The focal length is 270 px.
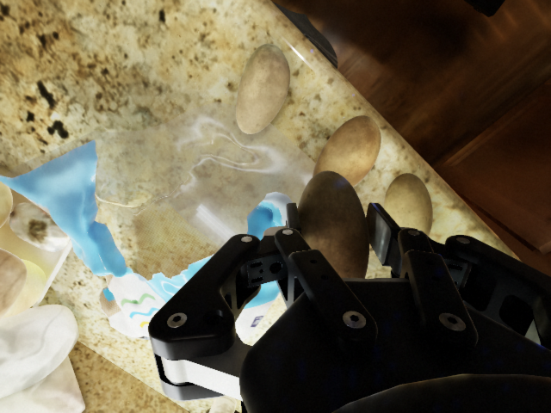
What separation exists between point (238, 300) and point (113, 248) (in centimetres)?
21.8

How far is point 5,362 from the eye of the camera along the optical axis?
385mm

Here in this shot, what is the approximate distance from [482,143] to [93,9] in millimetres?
1122

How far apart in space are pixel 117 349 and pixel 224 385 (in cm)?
56.4

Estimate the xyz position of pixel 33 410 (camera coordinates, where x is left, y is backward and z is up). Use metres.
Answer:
(0.367, -0.407, -0.310)

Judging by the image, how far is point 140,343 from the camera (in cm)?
48.9

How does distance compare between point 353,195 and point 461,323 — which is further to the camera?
point 353,195

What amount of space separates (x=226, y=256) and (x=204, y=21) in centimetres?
26.8

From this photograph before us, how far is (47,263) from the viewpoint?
43.3 centimetres

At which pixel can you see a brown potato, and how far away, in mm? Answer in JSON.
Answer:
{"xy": [354, 157], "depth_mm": 252}

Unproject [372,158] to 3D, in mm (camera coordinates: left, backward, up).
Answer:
(-93, -257, 46)

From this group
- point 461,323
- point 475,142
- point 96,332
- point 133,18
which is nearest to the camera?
point 461,323

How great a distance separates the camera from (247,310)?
0.297 m

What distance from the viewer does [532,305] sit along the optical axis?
8.9 cm

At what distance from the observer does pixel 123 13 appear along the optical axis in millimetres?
276

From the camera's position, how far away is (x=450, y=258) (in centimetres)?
11.4

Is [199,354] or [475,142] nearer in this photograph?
[199,354]

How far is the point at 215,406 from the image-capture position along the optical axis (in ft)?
1.607
